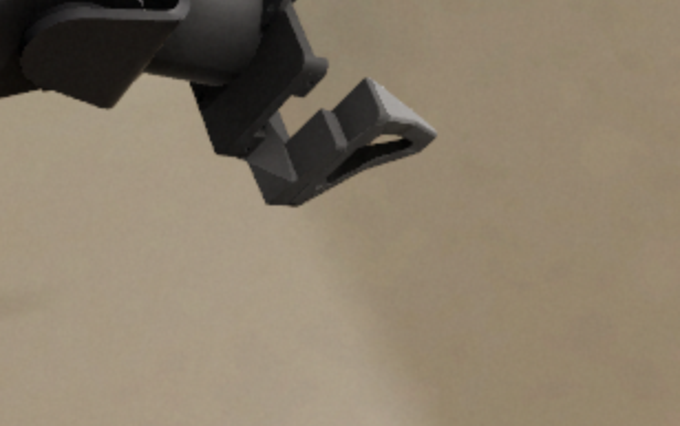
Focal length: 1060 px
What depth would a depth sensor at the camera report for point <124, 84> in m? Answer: ~0.401 meters.
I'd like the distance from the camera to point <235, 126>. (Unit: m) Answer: ~0.437 meters.
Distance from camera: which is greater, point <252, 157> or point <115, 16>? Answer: Point <252, 157>.
